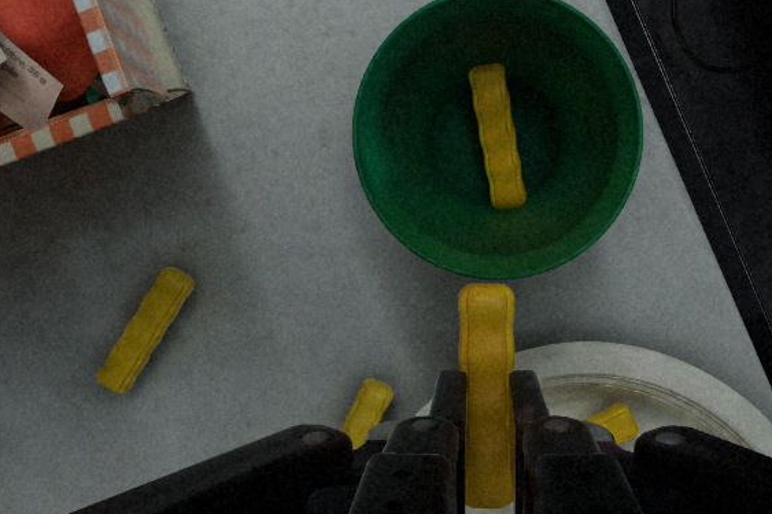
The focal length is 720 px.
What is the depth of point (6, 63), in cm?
20.3
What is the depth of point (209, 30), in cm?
27.8
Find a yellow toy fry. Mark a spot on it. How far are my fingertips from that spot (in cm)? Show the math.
Where the fingertips would meet: pixel (487, 411), depth ≈ 17.3 cm
Yellow toy fry: pixel (125, 359), depth ≈ 27.5 cm
Forward = object depth − fingertip depth = 27.5 − 17.3 = 10.2 cm
Right of the fingertips ≈ -13.6 cm
Down from the fingertips ≈ 1.0 cm
Straight-line distance = √(forward² + right² + down²) = √(10.2² + (-13.6)² + 1.0²) = 17.0 cm
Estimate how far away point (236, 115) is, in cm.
28.0
